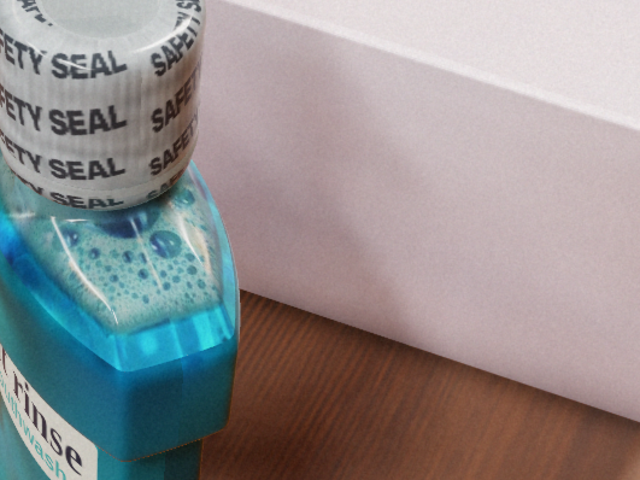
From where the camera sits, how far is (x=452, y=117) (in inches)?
16.50

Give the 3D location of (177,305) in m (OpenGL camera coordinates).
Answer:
(-0.023, -0.010, -0.312)

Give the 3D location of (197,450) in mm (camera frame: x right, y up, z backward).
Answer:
(-21, -37, -342)

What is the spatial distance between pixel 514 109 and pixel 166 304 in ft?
0.409

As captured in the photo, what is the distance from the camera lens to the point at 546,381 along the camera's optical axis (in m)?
0.469

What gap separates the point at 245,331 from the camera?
18.77 inches

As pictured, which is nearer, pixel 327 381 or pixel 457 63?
pixel 457 63

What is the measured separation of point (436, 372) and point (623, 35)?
3.90 inches

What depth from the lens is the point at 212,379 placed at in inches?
12.57

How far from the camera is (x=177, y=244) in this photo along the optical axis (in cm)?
31.6

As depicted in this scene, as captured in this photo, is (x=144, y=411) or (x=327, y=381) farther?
(x=327, y=381)

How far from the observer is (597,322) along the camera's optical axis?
449mm

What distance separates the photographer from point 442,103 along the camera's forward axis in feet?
1.368

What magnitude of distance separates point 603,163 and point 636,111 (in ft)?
0.045

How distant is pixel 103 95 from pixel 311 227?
6.73 inches

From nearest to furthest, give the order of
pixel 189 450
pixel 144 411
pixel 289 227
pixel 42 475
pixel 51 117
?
pixel 51 117 → pixel 144 411 → pixel 189 450 → pixel 42 475 → pixel 289 227

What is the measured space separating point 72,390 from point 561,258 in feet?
0.496

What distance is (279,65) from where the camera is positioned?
42.5 cm

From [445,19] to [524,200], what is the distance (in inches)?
1.71

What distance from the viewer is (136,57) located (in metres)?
0.290

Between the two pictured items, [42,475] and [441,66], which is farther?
[441,66]

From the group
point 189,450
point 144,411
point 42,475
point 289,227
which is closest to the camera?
point 144,411

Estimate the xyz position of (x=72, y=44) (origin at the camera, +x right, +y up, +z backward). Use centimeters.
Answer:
(-3.6, 2.9, -29.0)
